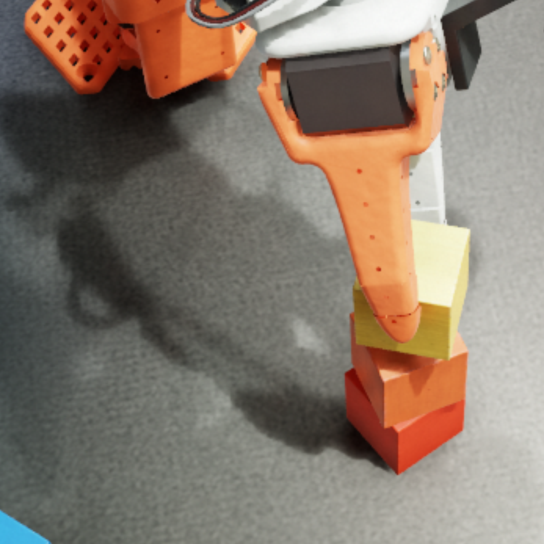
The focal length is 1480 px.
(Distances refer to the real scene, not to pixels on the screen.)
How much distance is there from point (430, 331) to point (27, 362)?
0.18 meters

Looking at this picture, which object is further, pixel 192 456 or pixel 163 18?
pixel 163 18

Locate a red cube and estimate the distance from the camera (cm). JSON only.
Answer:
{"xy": [414, 442], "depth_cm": 50.3}

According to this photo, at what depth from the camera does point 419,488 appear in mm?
509

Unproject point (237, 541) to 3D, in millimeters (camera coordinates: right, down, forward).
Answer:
(-12, 91, 502)

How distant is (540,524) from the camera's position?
498mm

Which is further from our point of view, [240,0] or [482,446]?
[482,446]

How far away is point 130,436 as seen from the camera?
1.738ft

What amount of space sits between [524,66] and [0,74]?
22.4 cm

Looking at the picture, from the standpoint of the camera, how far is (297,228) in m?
0.58

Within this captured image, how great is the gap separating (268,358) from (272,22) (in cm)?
18.8

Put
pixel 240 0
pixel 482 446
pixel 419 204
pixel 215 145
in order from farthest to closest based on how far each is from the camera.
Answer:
pixel 215 145
pixel 482 446
pixel 419 204
pixel 240 0

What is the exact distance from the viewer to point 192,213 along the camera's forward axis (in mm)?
588

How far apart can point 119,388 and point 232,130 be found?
129mm

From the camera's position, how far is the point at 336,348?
1.790 ft

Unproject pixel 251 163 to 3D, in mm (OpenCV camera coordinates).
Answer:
(-8, -44, 602)

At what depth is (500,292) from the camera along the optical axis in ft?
1.82

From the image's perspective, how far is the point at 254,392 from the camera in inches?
21.14
